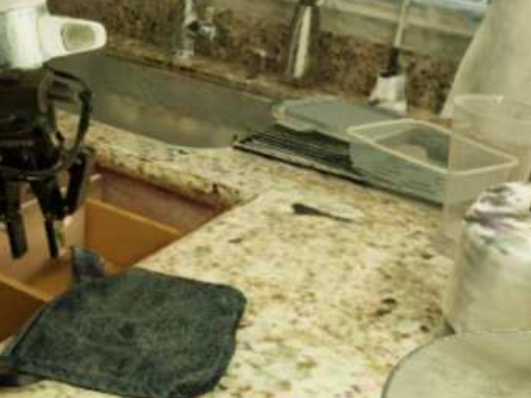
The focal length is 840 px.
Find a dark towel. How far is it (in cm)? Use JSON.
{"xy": [78, 347], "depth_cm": 73.0}
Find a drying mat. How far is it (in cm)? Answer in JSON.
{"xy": [316, 152], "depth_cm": 126.2}
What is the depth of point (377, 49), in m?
1.61
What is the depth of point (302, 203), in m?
1.11
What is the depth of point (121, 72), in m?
1.83
